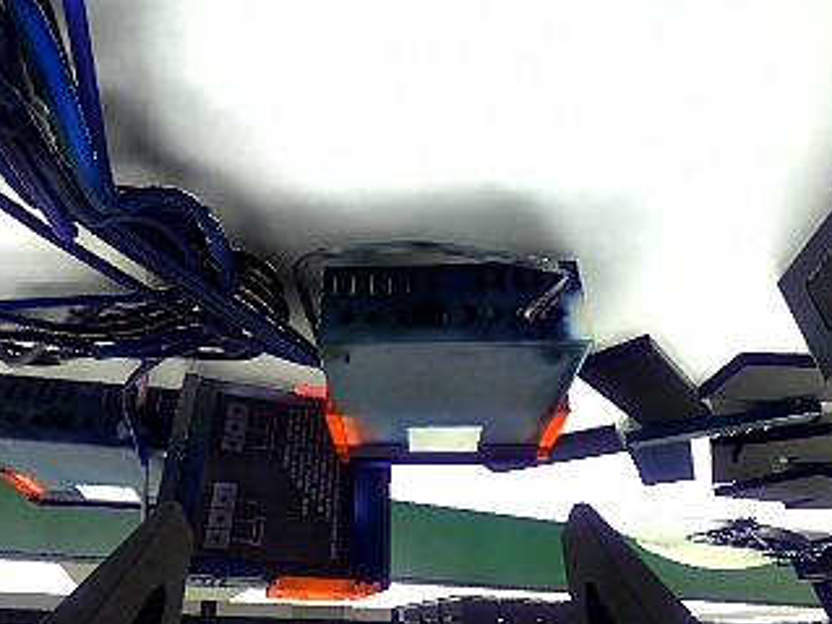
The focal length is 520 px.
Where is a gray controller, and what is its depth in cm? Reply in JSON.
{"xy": [502, 364], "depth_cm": 14.3}
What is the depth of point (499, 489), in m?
0.347
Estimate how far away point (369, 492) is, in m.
0.204
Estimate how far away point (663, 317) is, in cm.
17.1
